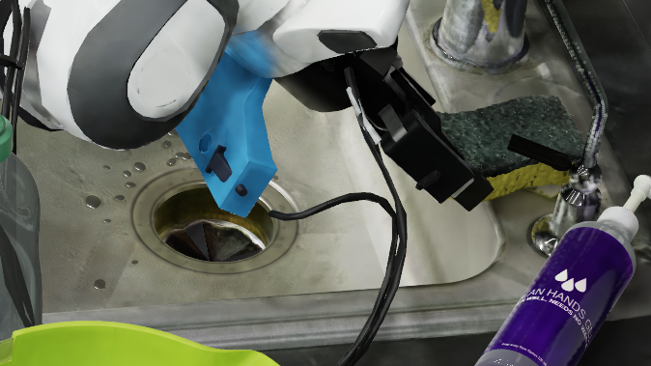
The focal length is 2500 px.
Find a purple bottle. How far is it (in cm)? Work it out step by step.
Pixel: (585, 290)
Edges: (530, 283), (598, 330)
Size in pixels = sqrt((598 - 530)^2 + (330 - 283)^2) = 83 px
True size ≈ 4.7 cm
Distance = focal length * true size / size in pixels = 2500 * 4.7 / 83 = 141.6 cm
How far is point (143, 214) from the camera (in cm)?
172.3
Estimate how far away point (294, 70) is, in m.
1.421
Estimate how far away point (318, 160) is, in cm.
178.8
